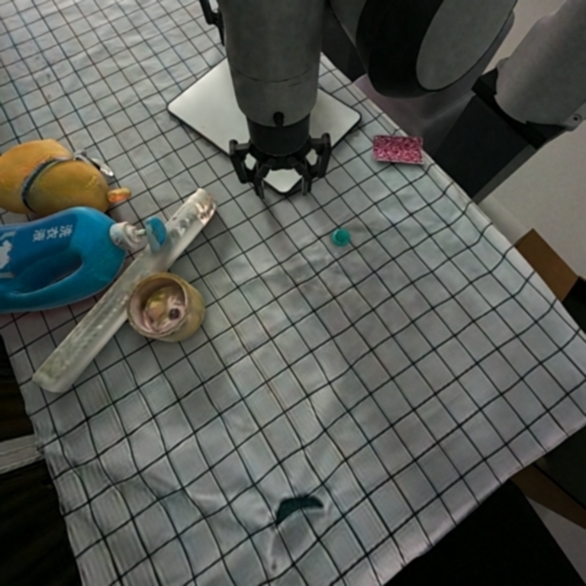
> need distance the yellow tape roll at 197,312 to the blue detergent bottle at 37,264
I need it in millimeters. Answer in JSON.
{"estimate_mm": 217}
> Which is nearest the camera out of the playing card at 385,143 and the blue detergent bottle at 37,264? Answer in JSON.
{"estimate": "blue detergent bottle"}
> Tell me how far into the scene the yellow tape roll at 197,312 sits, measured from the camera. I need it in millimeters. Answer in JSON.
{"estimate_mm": 374}
